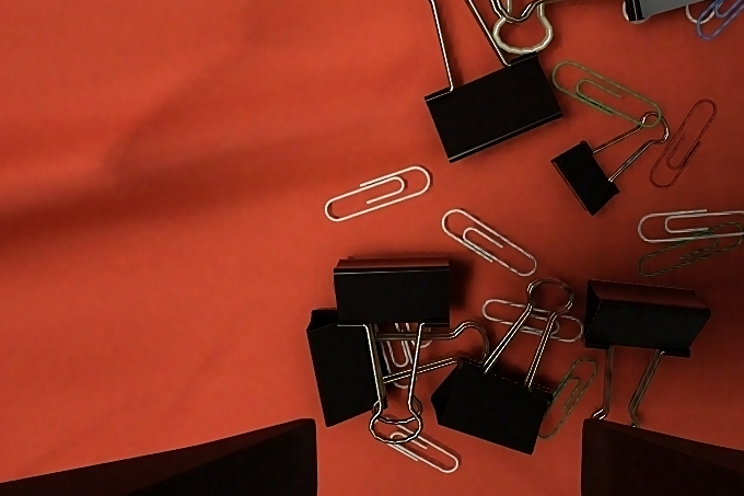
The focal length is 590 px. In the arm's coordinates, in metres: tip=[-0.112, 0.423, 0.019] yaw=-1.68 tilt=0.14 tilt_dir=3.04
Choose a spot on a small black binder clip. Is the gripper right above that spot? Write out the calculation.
Small black binder clip: at (580, 175)
Spot straight below the gripper: (444, 298)
Error right in the image ≈ 0.038 m
Error up in the image ≈ 0.033 m
Image right, in the arm's axes = (cos(yaw), sin(yaw)) = (cos(-1.68), sin(-1.68)) = (-0.109, -0.994)
Image up, in the arm's axes = (-sin(yaw), cos(yaw)) = (0.994, -0.109)
Move = error right × image right + error up × image up = 0.038 × (-0.109, -0.994) + 0.033 × (0.994, -0.109) = (0.029, -0.041) m
New position = tip + move = (-0.112, 0.423) + (0.029, -0.041) = (-0.083, 0.382) m
Distance to move = √(0.029² + (-0.041)²) = 0.050 m
Lined up (within 0.02 m)? 0.050 ≥ 0.02, so no
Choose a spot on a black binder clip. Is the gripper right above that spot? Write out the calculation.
Black binder clip: at (427, 285)
Spot straight below the gripper: (444, 298)
Error right in the image ≈ -0.005 m
Error up in the image ≈ 0.005 m
Image right, in the arm's axes = (cos(yaw), sin(yaw)) = (cos(-1.68), sin(-1.68)) = (-0.109, -0.994)
Image up, in the arm's axes = (-sin(yaw), cos(yaw)) = (0.994, -0.109)
Move = error right × image right + error up × image up = -0.005 × (-0.109, -0.994) + 0.005 × (0.994, -0.109) = (0.006, 0.004) m
New position = tip + move = (-0.112, 0.423) + (0.006, 0.004) = (-0.106, 0.427) m
Distance to move = √(0.006² + 0.004²) = 0.007 m
Lined up (within 0.02 m)? 0.007 < 0.02, so yes
